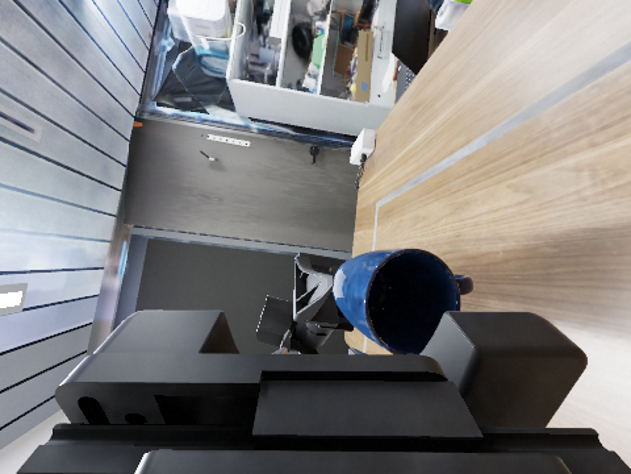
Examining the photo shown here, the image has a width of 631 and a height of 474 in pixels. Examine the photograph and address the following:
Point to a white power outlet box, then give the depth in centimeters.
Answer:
[363,142], 85.2 centimeters

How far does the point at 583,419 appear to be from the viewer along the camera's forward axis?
0.742ft

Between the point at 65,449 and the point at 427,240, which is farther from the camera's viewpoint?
the point at 427,240

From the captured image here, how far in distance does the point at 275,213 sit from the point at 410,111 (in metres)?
1.565

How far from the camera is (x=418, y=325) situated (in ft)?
0.782

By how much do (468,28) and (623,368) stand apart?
0.518 metres

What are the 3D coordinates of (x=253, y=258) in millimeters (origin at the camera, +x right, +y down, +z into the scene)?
(-509, 173, 2041)

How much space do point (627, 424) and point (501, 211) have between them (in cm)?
21.9

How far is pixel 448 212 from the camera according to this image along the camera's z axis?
437mm

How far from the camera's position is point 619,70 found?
0.759 ft

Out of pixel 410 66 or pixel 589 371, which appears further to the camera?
pixel 410 66

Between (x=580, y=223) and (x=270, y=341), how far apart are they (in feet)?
1.318

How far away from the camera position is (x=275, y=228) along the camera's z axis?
81.53 inches

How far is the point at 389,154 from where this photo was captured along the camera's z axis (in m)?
0.727

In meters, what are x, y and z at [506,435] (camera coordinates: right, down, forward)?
(0.028, 0.029, 0.038)

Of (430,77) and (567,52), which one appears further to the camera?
(430,77)

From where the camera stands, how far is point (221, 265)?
200.0cm

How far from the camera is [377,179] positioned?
0.797 meters
